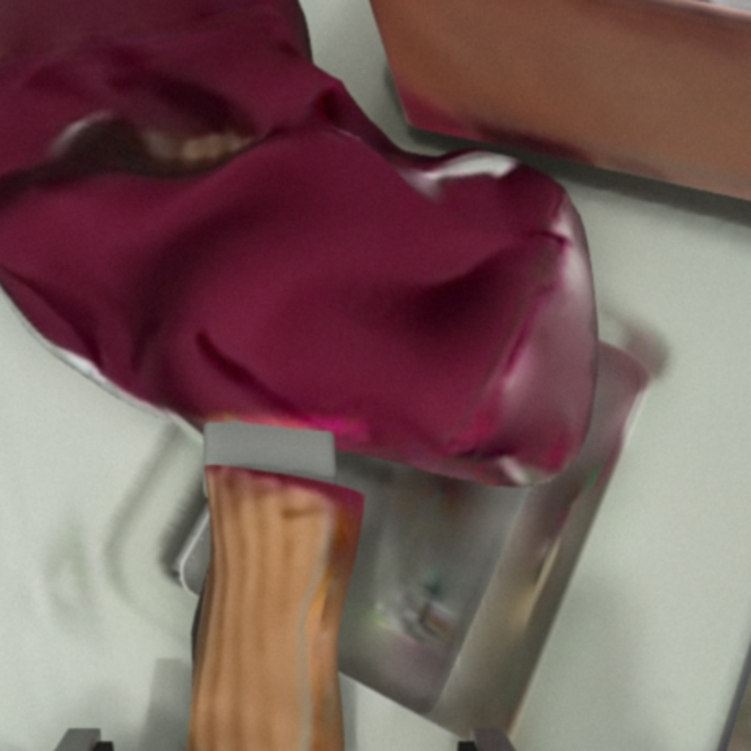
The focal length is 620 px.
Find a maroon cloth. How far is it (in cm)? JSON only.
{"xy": [200, 278], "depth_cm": 10.6}
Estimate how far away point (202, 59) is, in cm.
12.0
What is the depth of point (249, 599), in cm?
9.8
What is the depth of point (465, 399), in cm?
10.5
